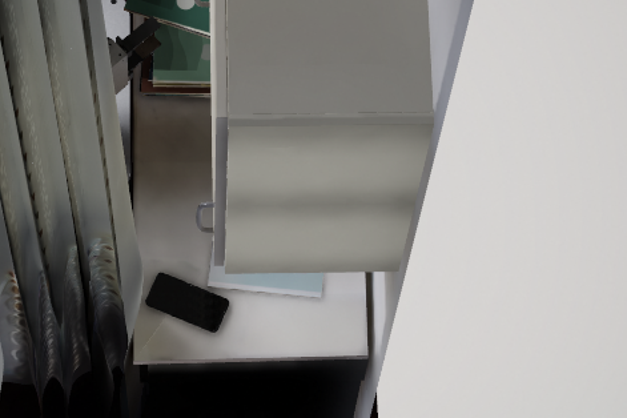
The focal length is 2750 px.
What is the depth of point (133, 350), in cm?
506.9
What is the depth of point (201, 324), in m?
5.08
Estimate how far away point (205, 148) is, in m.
5.21
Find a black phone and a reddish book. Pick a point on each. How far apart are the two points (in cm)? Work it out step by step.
Black phone: pixel (161, 298), depth ≈ 509.5 cm
Reddish book: pixel (148, 88), depth ≈ 523.5 cm
Offset in the image plane ≈ 39.1 cm
Depth offset = 523.5 - 509.5 = 14.0 cm
Total distance = sqrt(offset in the image plane^2 + depth offset^2) = sqrt(39.1^2 + 14.0^2) = 41.5 cm
